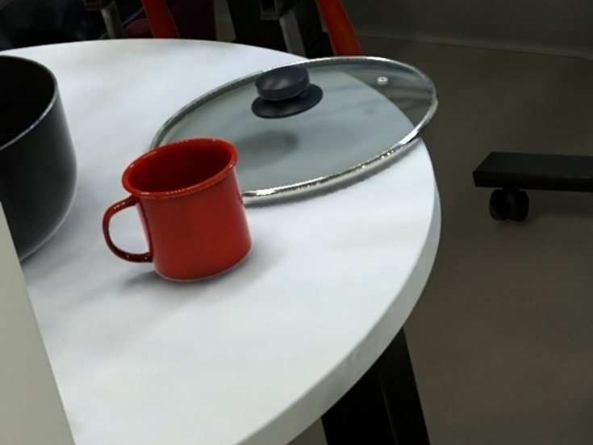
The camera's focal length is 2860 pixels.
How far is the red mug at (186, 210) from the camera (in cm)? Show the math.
Physical span ≈ 10.9 cm
Endpoints: (102, 224), (242, 201)
Apparent span = √((242 − 102)² + (224 − 201)²) = 142 px
Distance = focal length × physical span / apparent span = 2860 × 10.9 / 142 = 219.5 cm
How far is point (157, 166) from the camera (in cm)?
223.0
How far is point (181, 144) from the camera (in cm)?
223.2
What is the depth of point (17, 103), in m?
2.417
